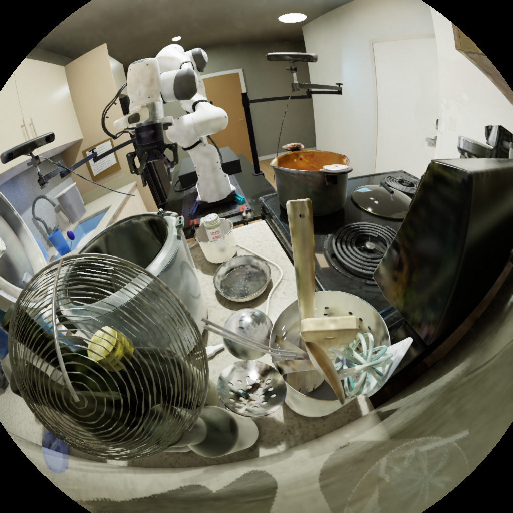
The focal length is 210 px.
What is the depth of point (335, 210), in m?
0.55
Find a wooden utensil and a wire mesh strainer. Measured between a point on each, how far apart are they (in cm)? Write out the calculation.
Wooden utensil: pixel (303, 241), depth: about 19.3 cm
Wire mesh strainer: pixel (111, 257), depth: about 10.2 cm
Offset in the image plane: about 12.9 cm
Depth offset = 19.3 - 10.2 = 9.1 cm
Distance = sqrt(offset in the image plane^2 + depth offset^2) = sqrt(12.9^2 + 9.1^2) = 15.8 cm
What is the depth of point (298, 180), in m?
0.50
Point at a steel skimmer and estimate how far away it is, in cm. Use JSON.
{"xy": [275, 377], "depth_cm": 15.7}
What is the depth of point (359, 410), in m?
0.24
